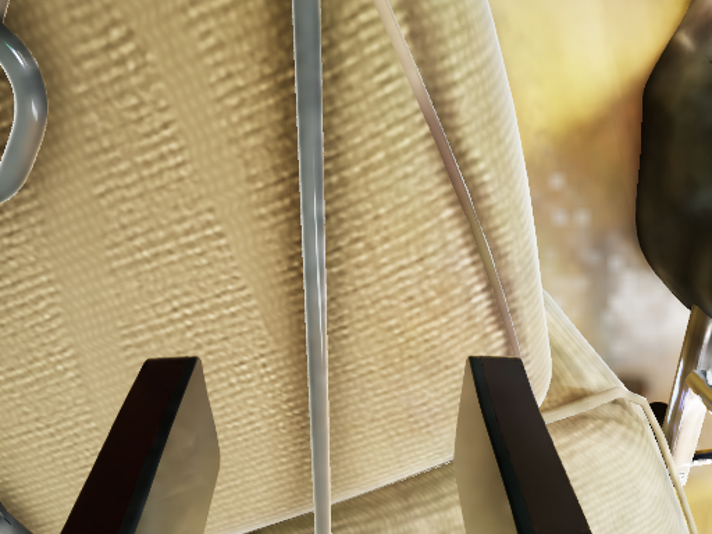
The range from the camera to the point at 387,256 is 164 mm.
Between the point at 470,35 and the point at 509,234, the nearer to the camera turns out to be the point at 470,35.
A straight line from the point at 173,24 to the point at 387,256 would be 78 mm long.
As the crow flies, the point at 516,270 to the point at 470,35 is 71 mm.
